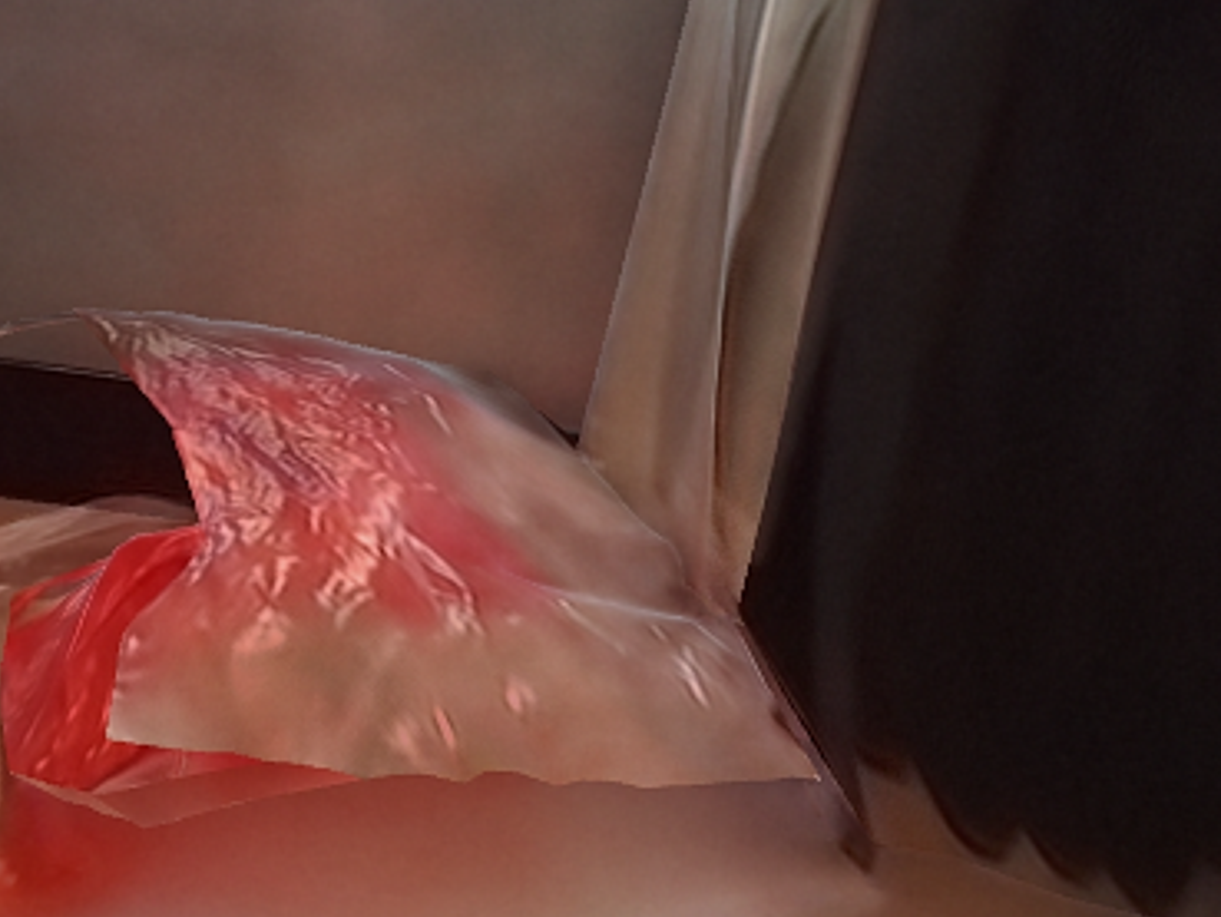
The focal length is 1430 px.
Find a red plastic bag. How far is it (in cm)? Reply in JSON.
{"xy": [378, 491], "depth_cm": 64.6}
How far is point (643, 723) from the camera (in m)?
0.655
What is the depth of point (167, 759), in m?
0.632
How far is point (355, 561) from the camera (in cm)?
59.8
